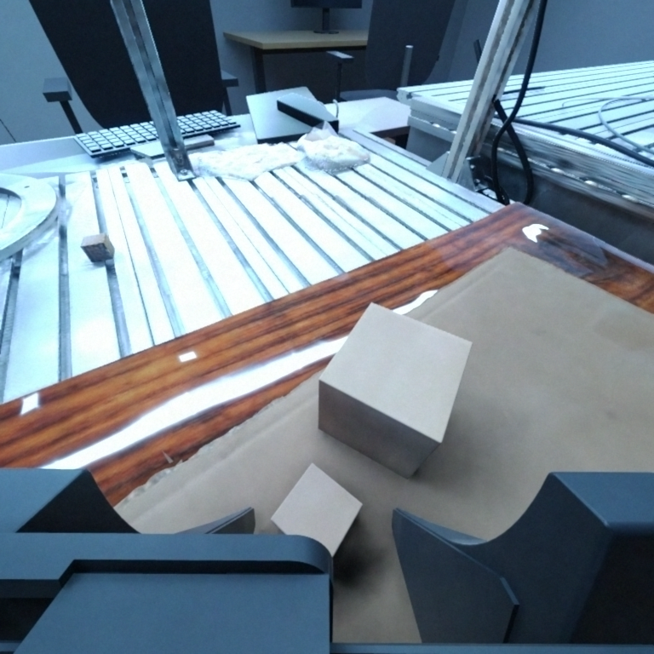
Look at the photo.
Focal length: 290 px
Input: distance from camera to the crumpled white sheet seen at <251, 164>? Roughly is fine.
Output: 46 cm
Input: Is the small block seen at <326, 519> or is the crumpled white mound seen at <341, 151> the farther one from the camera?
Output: the crumpled white mound
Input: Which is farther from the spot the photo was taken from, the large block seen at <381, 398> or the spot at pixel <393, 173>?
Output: the spot at pixel <393, 173>
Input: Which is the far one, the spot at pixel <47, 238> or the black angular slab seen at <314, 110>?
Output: the black angular slab seen at <314, 110>
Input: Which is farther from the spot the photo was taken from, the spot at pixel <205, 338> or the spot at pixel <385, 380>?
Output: the spot at pixel <205, 338>
